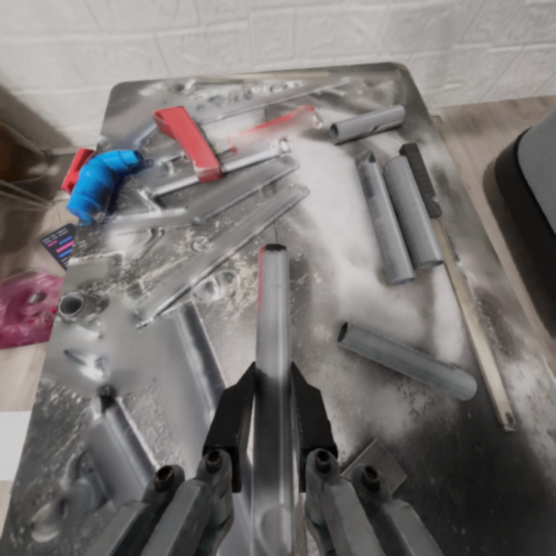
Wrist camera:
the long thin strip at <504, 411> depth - 7 in
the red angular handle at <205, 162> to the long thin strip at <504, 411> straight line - 14 in
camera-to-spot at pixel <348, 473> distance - 6 in
